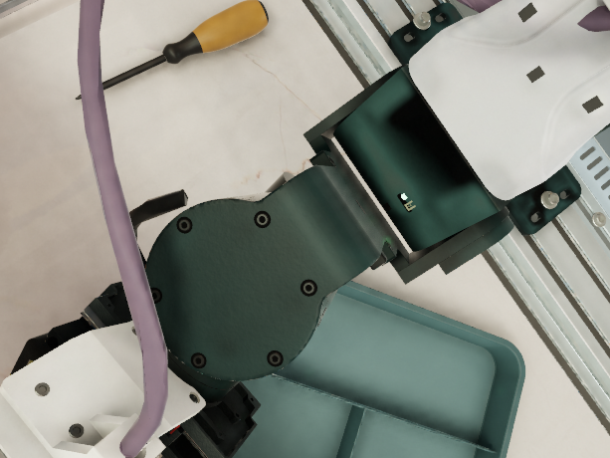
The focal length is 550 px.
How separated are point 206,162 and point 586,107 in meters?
0.284

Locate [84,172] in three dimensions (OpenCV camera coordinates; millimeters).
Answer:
(-154, -39, 387)

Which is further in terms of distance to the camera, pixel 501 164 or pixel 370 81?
pixel 370 81

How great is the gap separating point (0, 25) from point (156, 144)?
0.467 ft

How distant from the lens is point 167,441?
24.8 cm

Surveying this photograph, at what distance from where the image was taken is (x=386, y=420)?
1.314ft

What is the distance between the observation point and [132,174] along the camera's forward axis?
39.3 centimetres

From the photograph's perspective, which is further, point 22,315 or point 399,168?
point 22,315

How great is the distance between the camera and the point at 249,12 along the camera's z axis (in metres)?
0.404

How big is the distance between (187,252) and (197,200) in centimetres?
23.6

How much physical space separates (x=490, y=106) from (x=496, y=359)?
285 millimetres

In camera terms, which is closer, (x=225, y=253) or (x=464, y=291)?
(x=225, y=253)

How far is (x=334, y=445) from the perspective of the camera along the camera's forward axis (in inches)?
15.35

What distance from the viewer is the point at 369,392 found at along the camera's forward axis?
401 millimetres

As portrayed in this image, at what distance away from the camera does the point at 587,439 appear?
0.434m

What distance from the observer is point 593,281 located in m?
0.459

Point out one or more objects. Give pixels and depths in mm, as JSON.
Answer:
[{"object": "screwdriver", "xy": [200, 40], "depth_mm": 400}]

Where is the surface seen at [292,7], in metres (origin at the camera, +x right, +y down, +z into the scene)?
(-0.010, -0.176, 0.441)
